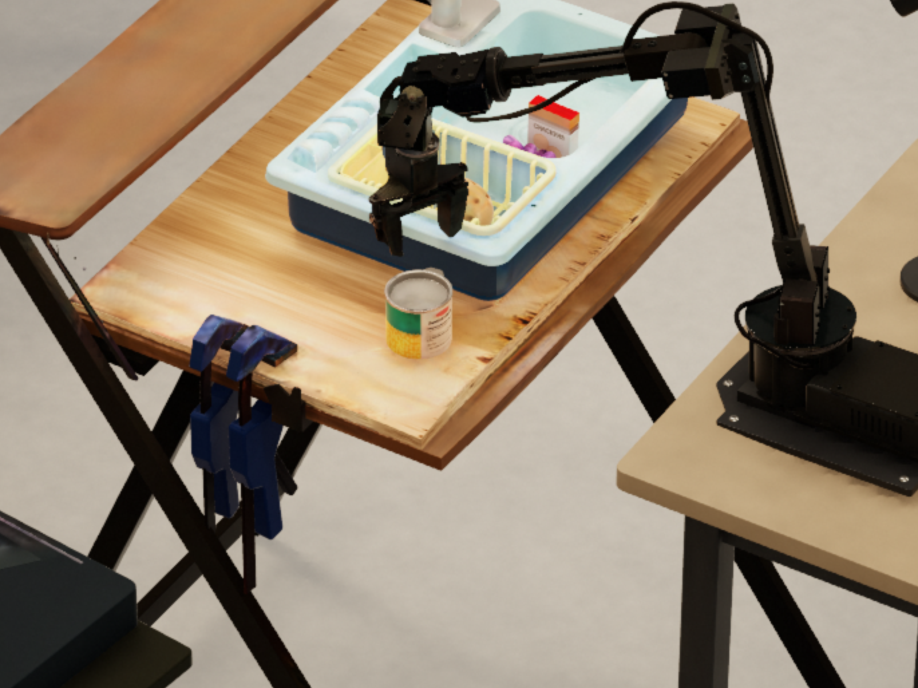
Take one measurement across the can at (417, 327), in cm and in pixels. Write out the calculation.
Actual span ≈ 6.1 cm
Opposite edges: (385, 327), (452, 327)
Span in the image = 452 − 385 = 67 px
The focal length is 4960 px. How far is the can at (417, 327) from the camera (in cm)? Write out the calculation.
Depth = focal length × actual span / span in the image = 4960 × 6.1 / 67 = 451.6 cm
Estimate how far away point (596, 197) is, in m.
4.670
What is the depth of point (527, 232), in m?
4.526
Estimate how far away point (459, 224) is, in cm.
449.7
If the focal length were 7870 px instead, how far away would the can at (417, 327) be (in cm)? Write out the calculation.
Depth = focal length × actual span / span in the image = 7870 × 6.1 / 67 = 716.5 cm
